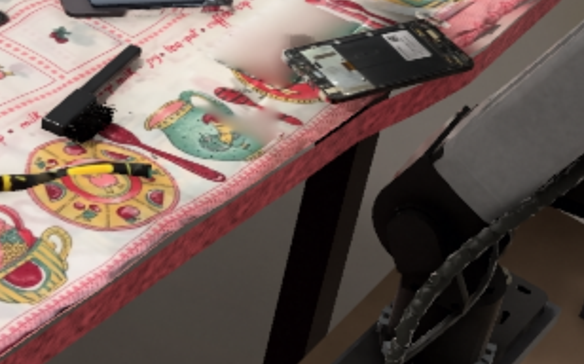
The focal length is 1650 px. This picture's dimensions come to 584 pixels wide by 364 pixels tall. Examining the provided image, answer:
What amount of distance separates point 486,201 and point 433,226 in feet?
0.110

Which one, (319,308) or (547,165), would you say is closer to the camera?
(547,165)

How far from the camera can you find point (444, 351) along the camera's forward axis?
0.982 metres

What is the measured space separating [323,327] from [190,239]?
845 millimetres

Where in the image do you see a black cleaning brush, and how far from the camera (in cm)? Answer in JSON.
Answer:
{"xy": [73, 122], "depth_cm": 116.1}

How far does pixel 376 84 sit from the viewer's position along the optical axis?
1.283 metres

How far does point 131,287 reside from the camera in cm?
109.5

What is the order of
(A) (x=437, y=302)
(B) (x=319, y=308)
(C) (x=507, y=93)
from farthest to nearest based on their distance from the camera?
1. (B) (x=319, y=308)
2. (A) (x=437, y=302)
3. (C) (x=507, y=93)

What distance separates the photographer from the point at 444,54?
1.334 metres

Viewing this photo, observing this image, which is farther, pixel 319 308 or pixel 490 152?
pixel 319 308

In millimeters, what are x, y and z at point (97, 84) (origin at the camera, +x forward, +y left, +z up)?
(1205, 142, 71)

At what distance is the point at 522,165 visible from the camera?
895 millimetres

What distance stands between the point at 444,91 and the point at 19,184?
0.413 meters

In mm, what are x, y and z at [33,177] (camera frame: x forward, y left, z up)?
(1111, 173, 3)

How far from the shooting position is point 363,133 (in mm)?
1303

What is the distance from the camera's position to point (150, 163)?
114.3 centimetres

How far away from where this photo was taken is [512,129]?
0.889m

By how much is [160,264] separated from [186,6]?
29.2 cm
